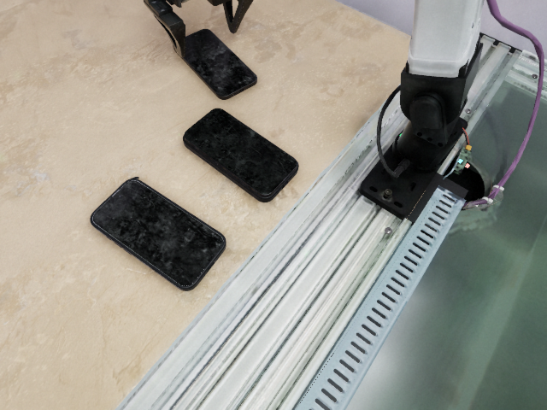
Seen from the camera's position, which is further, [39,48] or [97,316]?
[39,48]

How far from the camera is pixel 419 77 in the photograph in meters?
0.367

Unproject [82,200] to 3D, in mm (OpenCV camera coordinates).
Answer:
(-234, -6, 434)

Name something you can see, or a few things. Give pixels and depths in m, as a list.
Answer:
- phone case (132, 252): 0.390 m
- black phone (202, 55): 0.558 m

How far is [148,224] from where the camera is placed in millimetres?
409

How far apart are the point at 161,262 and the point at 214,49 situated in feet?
1.185

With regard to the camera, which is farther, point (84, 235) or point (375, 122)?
point (375, 122)

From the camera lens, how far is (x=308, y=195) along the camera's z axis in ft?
1.561

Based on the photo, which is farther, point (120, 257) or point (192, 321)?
point (120, 257)

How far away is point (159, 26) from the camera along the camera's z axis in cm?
60.5

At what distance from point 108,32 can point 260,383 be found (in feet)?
1.921

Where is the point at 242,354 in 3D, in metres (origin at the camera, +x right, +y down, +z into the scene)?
(-0.032, 0.152, 0.359)

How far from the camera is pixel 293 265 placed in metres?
0.408

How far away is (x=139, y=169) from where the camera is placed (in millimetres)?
460

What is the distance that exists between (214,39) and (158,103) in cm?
15.3

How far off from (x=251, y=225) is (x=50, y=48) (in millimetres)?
448

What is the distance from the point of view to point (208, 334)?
0.383 m

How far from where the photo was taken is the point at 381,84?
1.846 feet
